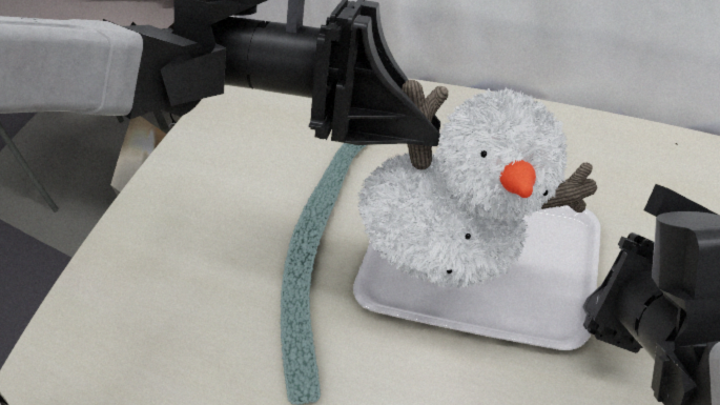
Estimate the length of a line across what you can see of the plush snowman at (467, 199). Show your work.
Physical size ≈ 18.2 cm
Edges: (387, 261), (562, 128)
Size in the image = √((562 − 387)² + (261 − 128)²) = 220 px
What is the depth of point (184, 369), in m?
0.521
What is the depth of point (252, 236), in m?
0.643
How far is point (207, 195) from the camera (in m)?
0.692
